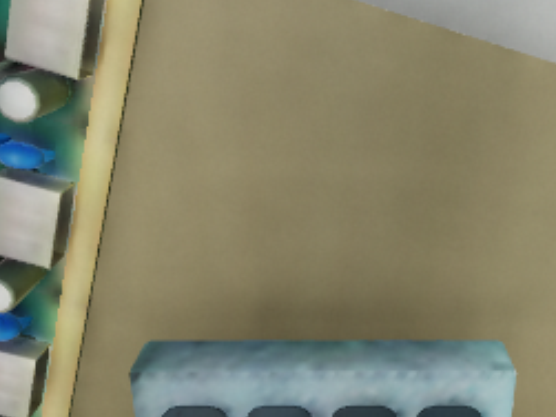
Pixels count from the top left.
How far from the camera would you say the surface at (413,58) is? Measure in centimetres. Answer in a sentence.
The distance from the camera to the surface at (413,58) is 9.1 cm.
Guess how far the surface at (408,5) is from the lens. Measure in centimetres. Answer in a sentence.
The surface at (408,5) has a depth from the camera of 9.1 cm.
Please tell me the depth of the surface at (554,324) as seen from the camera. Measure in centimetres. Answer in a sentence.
The z-distance from the camera to the surface at (554,324) is 10.4 cm.
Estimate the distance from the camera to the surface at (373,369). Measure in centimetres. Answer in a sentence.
The picture puts the surface at (373,369) at a depth of 6.9 cm.
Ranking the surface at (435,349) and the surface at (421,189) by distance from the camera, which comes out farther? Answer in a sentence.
Out of the surface at (435,349) and the surface at (421,189), the one further from the camera is the surface at (421,189).
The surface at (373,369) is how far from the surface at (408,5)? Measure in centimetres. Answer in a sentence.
The distance from the surface at (408,5) to the surface at (373,369) is 5.5 cm.
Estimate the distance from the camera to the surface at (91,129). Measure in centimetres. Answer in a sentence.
From where the picture was taken, the surface at (91,129) is about 9.8 cm away.
